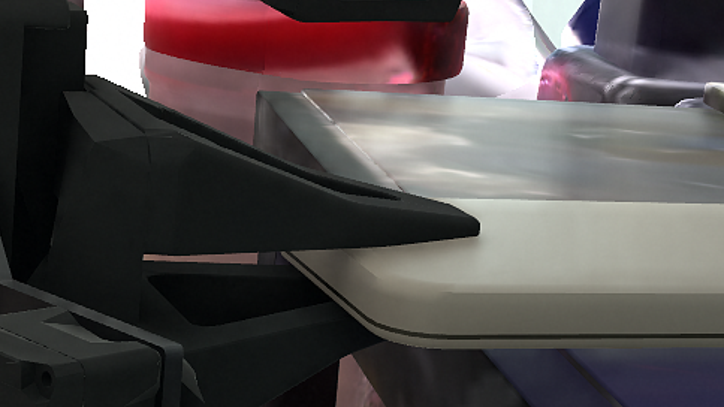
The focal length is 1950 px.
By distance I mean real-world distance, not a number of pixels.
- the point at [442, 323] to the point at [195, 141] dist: 0.05 m.
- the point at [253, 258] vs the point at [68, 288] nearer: The point at [68, 288].
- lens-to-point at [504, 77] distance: 1.22 m.
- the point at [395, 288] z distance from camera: 0.33 m.
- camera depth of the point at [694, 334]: 0.35 m.
